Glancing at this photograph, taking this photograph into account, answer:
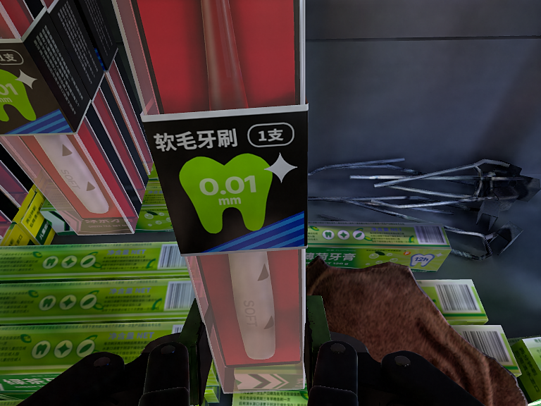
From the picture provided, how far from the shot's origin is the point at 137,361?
0.113m

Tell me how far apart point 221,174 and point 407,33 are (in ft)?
1.031

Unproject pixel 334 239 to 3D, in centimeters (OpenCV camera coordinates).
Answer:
(6.4, 3.6, 35.3)

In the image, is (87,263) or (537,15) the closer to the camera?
(87,263)

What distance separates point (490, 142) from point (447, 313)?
273 mm

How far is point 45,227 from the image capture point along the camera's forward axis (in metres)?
0.395

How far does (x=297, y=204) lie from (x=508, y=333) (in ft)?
1.136

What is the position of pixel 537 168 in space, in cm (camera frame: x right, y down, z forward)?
(35.5, -4.5, 47.0)

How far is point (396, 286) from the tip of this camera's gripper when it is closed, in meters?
0.129

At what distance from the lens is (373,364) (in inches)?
4.37

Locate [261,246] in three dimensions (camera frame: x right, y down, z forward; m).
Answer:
(-0.003, 0.013, 0.107)

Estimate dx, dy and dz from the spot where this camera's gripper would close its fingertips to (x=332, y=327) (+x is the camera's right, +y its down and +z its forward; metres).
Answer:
(0.046, 0.032, 0.076)

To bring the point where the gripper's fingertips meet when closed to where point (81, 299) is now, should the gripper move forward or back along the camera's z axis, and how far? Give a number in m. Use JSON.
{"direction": "forward", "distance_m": 0.107}

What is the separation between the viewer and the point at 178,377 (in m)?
0.098

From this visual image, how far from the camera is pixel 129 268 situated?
0.923 feet

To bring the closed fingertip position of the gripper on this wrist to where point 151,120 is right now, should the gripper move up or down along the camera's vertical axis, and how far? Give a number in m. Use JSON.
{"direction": "up", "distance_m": 0.069}

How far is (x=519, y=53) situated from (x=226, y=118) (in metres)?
0.389

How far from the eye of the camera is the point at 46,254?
29.1cm

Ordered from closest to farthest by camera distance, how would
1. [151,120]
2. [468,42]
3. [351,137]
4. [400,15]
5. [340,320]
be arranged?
[151,120]
[340,320]
[400,15]
[468,42]
[351,137]

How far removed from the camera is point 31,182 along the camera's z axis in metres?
0.259

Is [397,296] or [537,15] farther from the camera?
[537,15]

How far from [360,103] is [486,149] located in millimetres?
185

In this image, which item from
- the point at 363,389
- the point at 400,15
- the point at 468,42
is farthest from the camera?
the point at 468,42

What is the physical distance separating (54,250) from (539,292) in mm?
463

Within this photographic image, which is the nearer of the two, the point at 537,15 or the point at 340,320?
the point at 340,320

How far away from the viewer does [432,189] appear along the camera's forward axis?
0.459 m

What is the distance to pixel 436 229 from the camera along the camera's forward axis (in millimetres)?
361
